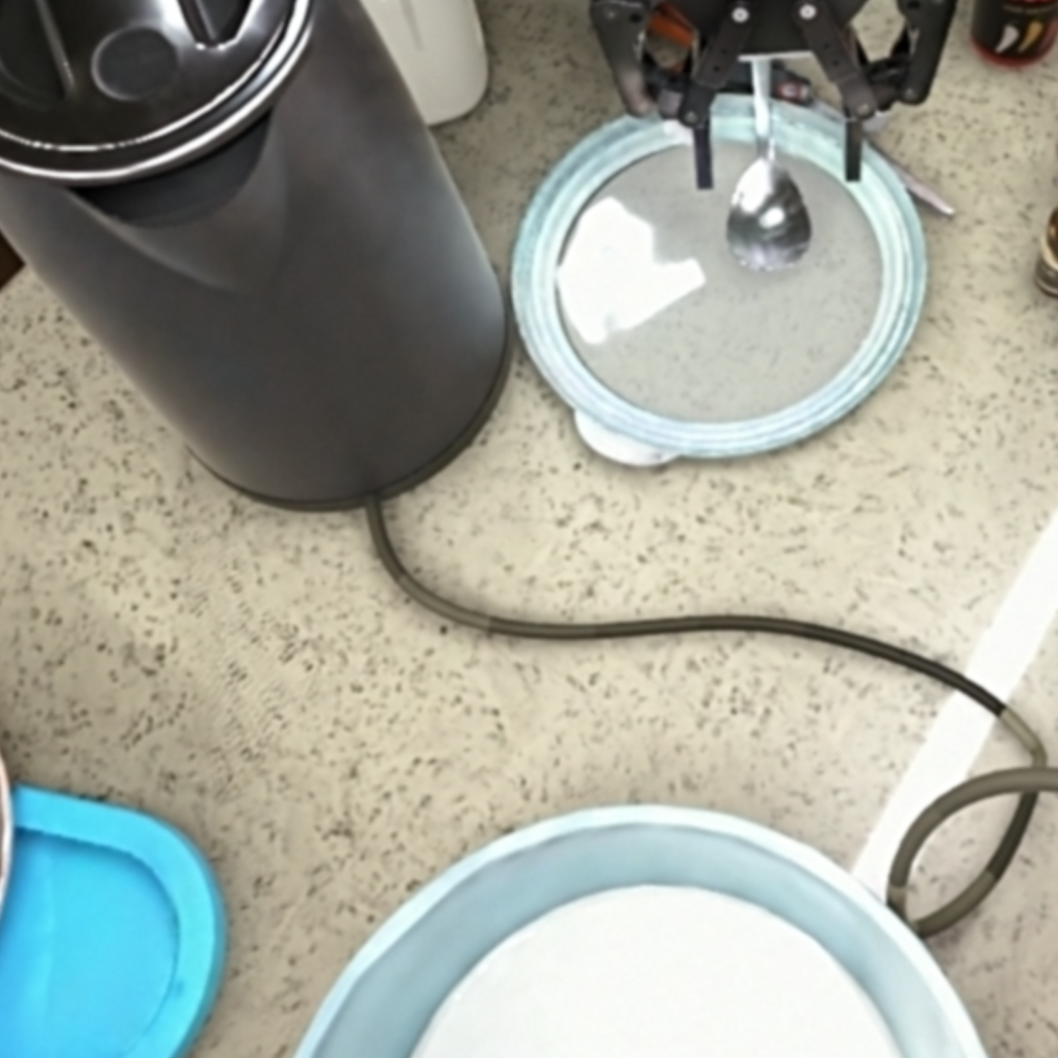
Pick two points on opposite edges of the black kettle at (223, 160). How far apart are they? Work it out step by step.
Actual size ≈ 13.3 cm
Edge pixels: (49, 291), (384, 40)
Size in pixels = sqrt((384 - 49)^2 + (291 - 40)^2) = 419 px
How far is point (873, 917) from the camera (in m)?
0.410
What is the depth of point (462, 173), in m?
0.661
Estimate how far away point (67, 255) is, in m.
0.405
